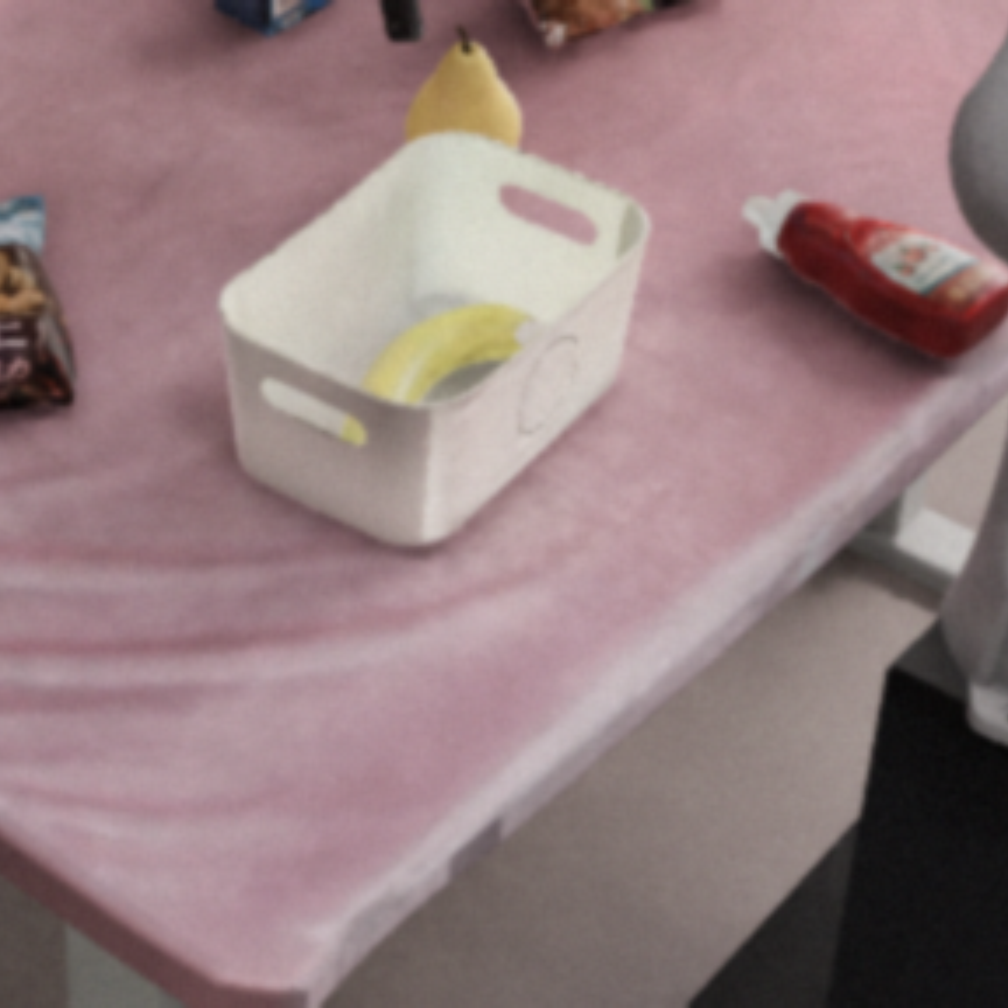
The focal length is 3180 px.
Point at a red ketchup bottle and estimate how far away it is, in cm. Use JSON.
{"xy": [904, 288], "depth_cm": 189.0}
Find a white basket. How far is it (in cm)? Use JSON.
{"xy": [397, 481], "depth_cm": 170.7}
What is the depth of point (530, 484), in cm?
179.5
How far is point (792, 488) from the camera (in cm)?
180.3
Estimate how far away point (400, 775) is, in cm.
161.5
